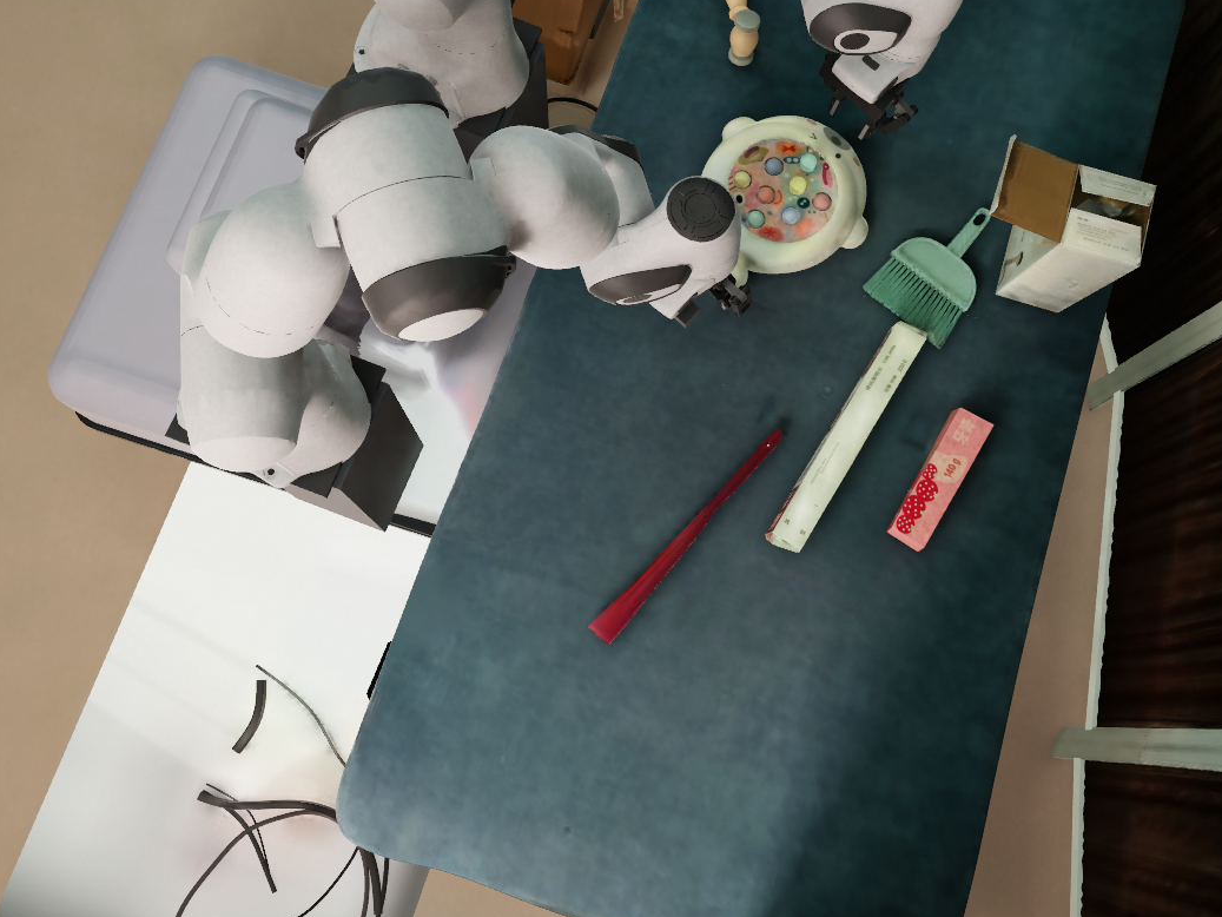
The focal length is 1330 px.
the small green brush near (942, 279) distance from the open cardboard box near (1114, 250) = 0.22 meters.
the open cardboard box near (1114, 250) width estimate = 0.20 meters.
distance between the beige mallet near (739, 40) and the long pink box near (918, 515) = 0.65 meters.
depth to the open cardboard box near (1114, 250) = 1.61 meters.
